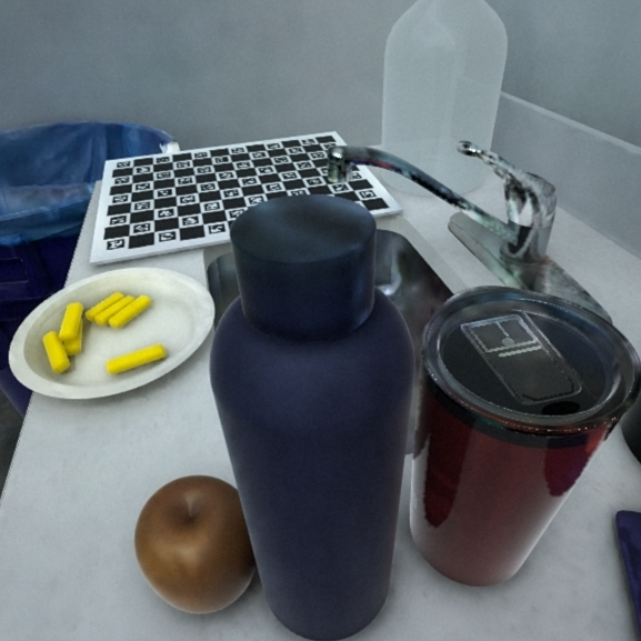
Distance of point (126,520) from camera < 70 centimeters? Format: JSON
Answer: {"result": true}
please estimate depth for point (39,102)
(in cm) Format: JSON
Answer: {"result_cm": 121.6}
Is the separation between the tumbler @ (491,480) and the camera under 50 centimeters? Format: JSON
Answer: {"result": true}
Tell me the distance from the viewpoint to the dark blue bottle @ (326,528). (in cm) Format: JSON
Answer: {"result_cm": 17.3}
